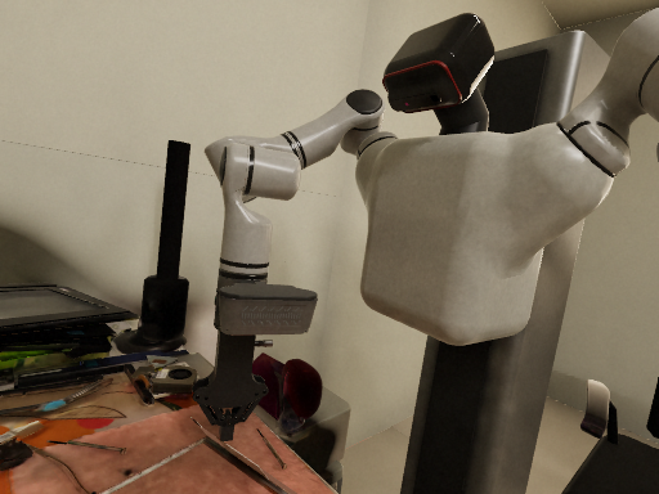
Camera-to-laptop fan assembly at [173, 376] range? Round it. 64 centimeters
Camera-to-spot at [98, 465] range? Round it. 45 centimeters
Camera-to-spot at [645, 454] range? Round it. 111 centimeters
